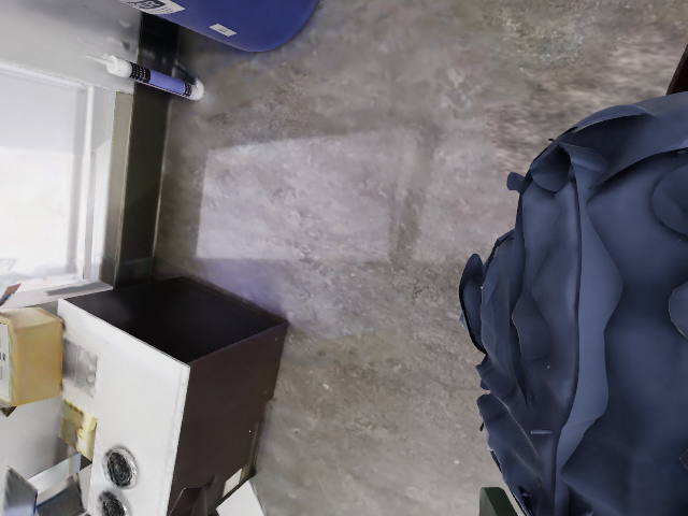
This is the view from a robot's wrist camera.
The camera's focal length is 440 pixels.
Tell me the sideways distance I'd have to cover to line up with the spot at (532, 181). 0.107 m to the right
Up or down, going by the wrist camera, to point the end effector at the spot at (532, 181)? up
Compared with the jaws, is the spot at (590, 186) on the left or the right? right
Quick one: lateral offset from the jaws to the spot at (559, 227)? 0.111 m to the right
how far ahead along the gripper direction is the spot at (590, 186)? 0.077 m
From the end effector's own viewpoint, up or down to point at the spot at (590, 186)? up
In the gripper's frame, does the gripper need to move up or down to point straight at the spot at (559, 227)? up
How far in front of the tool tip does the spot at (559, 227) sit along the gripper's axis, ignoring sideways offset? 0.087 m
